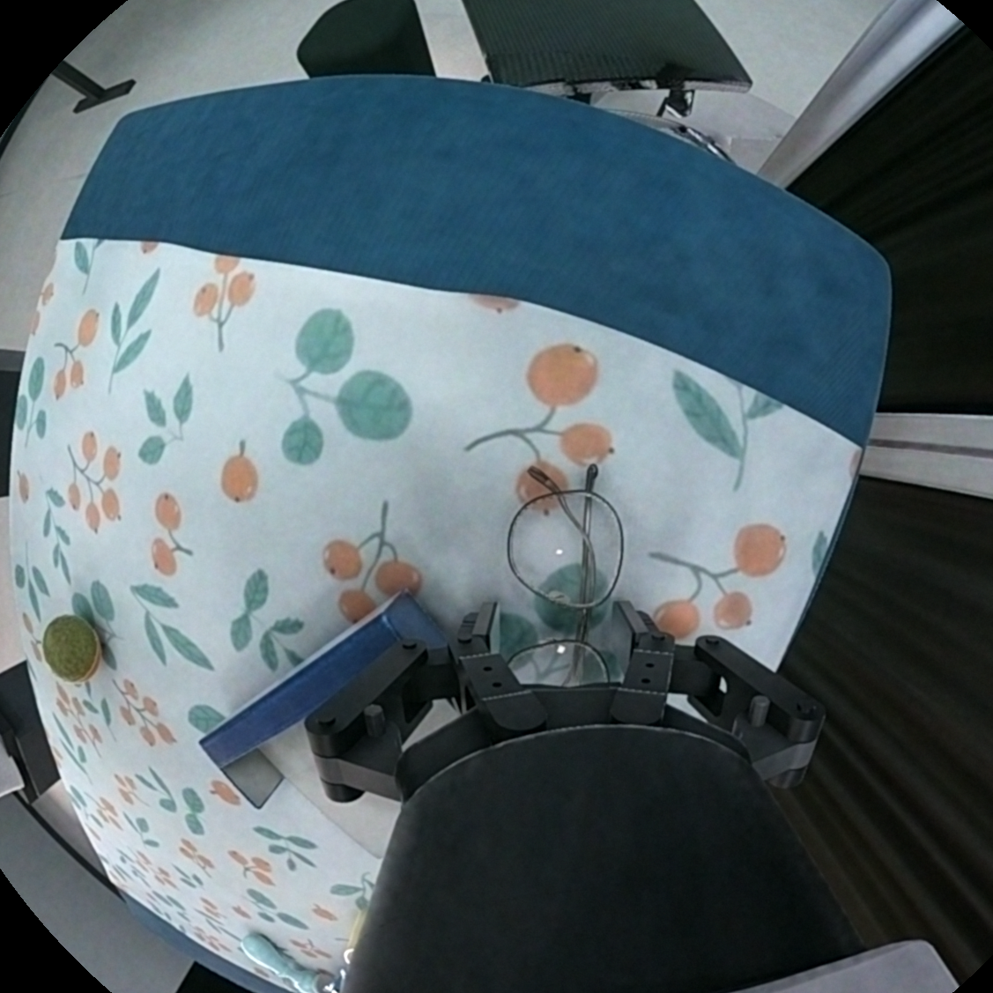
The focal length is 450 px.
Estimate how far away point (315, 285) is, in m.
0.17
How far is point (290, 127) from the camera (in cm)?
16.3
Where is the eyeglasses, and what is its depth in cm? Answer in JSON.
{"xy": [598, 540], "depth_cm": 17.6}
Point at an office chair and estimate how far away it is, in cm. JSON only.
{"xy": [531, 28], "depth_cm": 38.8}
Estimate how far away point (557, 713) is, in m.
0.10
